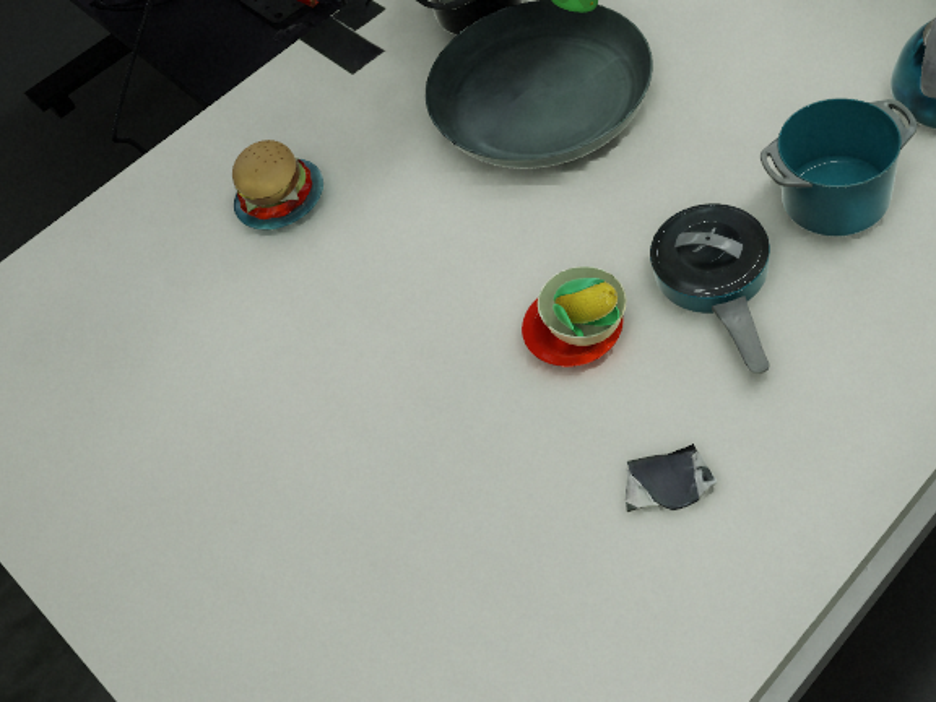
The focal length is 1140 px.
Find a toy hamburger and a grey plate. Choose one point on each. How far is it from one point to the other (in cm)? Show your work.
Toy hamburger: at (272, 164), depth ~ 116.6 cm
Grey plate: at (528, 73), depth ~ 127.8 cm
Difference across the image ~ 28.2 cm
Depth difference = 127.8 - 116.6 = 11.2 cm
Distance = sqrt(difference across the image**2 + depth difference**2) = sqrt(28.2**2 + 11.2**2) = 30.3 cm
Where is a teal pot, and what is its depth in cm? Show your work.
Pixel: (829, 169)
Edges: (806, 230), (854, 99)
Apparent size = sqrt((854 - 806)**2 + (230 - 99)**2) = 140 px
Actual size ~ 13.3 cm
Distance from the camera = focal length * actual size / apparent size = 1140 * 13.3 / 140 = 108.3 cm
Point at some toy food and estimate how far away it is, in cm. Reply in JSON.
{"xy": [587, 296], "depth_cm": 101.9}
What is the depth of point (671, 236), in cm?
108.3
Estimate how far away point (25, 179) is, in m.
2.404
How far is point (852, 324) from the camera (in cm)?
104.2
